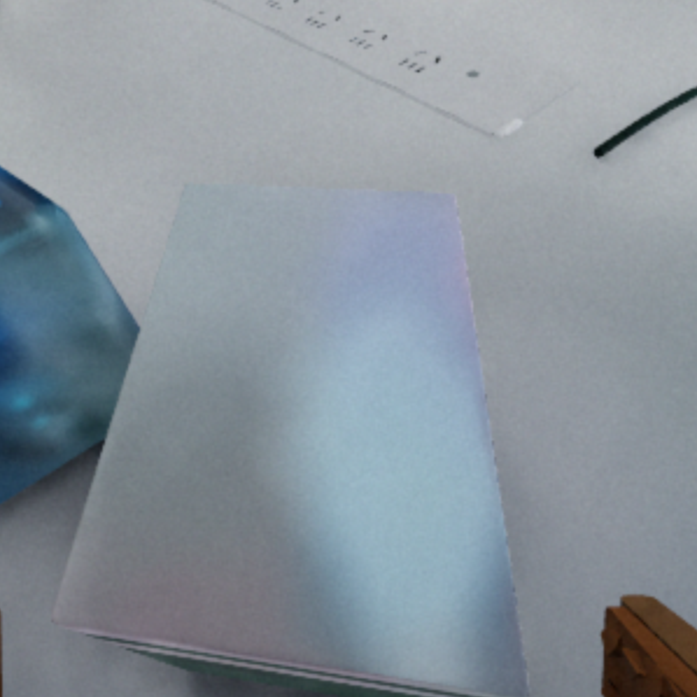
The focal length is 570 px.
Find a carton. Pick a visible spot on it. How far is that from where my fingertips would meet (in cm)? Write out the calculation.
Where the fingertips would meet: pixel (299, 653), depth ~ 6.9 cm
Carton: pixel (371, 551), depth ~ 8.8 cm
Forward = object depth - fingertip depth = 8.8 - 6.9 = 1.9 cm
Right of the fingertips ~ 1.1 cm
Down from the fingertips ~ -0.5 cm
Total distance = sqrt(forward**2 + right**2 + down**2) = sqrt(1.9**2 + 1.1**2 + (-0.5)**2) = 2.3 cm
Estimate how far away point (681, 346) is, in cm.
19.7
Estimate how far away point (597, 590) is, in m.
0.151
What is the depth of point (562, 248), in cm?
23.0
